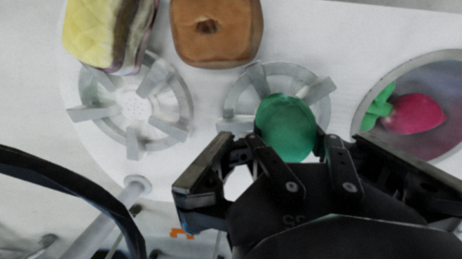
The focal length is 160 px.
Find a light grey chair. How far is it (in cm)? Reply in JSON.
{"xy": [45, 243], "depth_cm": 102.9}
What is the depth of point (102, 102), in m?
0.200
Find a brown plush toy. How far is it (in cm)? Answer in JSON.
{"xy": [227, 34], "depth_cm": 11.7}
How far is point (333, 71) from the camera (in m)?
0.181
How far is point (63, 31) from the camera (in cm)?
12.3
